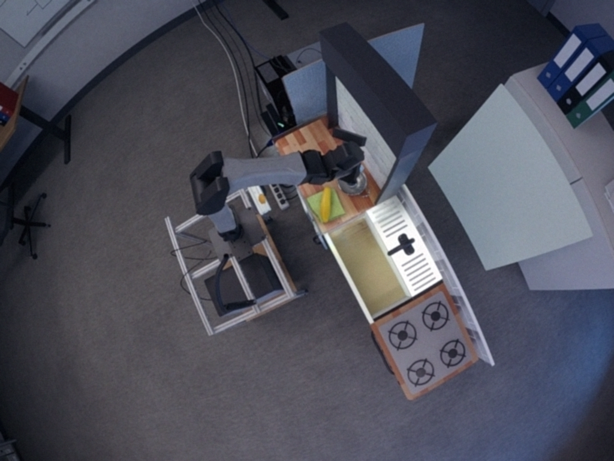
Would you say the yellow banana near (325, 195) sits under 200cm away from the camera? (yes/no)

yes

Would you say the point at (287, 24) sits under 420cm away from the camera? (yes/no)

yes

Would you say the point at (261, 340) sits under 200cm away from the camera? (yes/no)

yes

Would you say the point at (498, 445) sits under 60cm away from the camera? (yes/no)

no

